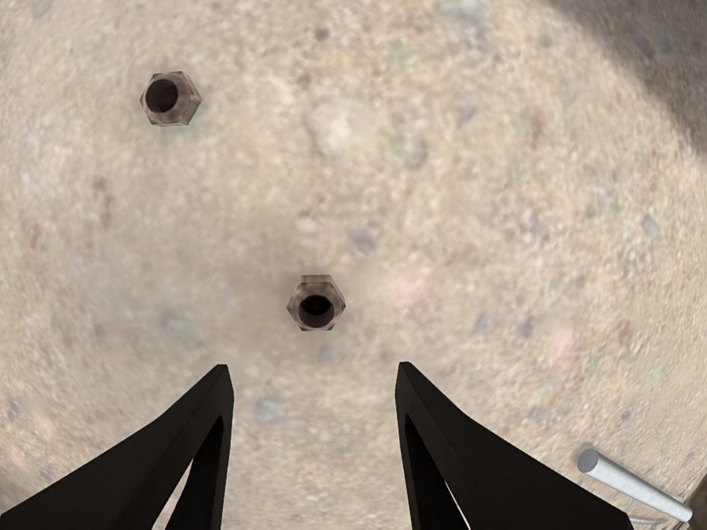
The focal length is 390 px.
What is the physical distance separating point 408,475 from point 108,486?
0.245 feet

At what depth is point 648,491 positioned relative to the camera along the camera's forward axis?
7.76 inches

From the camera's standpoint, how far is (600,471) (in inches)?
7.10

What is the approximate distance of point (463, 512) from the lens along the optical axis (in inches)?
2.22

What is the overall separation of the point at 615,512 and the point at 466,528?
0.051 m

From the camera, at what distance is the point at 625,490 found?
0.191m

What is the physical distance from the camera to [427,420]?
78mm

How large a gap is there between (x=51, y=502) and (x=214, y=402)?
2.01 inches

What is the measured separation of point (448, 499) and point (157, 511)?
0.069 m

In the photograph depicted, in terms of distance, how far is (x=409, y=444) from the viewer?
0.094m

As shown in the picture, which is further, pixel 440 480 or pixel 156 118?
pixel 156 118

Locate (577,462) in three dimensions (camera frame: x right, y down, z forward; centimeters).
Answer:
(14.1, 12.3, 19.2)

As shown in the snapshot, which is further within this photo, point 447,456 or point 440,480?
point 440,480

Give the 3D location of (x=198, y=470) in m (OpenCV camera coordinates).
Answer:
(-0.039, 0.054, 0.085)

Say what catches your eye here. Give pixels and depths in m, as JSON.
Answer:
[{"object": "light grey rod", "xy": [610, 478], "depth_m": 0.184}, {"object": "lug nut", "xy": [307, 302], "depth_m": 0.148}]

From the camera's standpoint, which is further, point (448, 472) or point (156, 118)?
point (156, 118)

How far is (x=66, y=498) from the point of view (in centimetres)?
4.0

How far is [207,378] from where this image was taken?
3.61 inches
